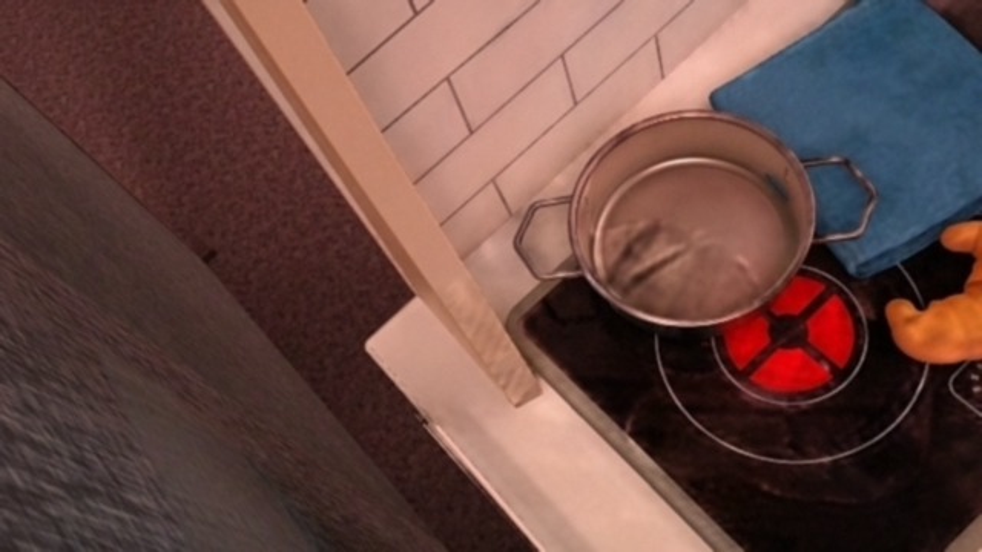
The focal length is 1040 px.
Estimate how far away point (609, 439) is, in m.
0.422
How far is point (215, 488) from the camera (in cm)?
42.1
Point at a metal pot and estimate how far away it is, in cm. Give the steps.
Position in the image: (703, 267)
Edges: (622, 130), (768, 311)
Size in the image = √((768 − 622)² + (311 − 130)²) = 233 px
Physical size ≈ 9.8 cm
Depth = focal length × physical size ÷ size in the image = 1040 × 9.8 ÷ 233 = 43.7 cm
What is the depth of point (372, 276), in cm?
122.9
